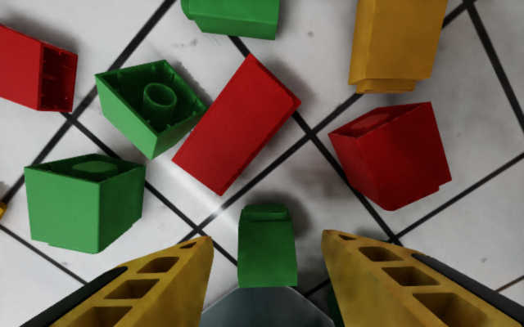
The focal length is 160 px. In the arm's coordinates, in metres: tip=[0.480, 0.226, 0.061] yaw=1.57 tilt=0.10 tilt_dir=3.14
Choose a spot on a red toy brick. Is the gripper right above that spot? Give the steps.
Red toy brick: pixel (241, 109)
Where the gripper would land: (265, 234)
Error right in the picture ≈ -0.008 m
Error up in the picture ≈ 0.068 m
Picture right, in the arm's axes = (cos(yaw), sin(yaw)) = (cos(1.57), sin(1.57)) = (0.001, 1.000)
Picture up, in the arm's axes = (-sin(yaw), cos(yaw)) = (-1.000, 0.001)
Move = error right × picture right + error up × picture up = -0.008 × (0.001, 1.000) + 0.068 × (-1.000, 0.001) = (-0.068, -0.008) m
New position = tip + move = (0.480, 0.226) + (-0.068, -0.008) = (0.412, 0.218) m
Length of the move = √((-0.068)² + (-0.008)²) = 0.068 m
Lined up (within 0.02 m)? 0.068 ≥ 0.02, so no
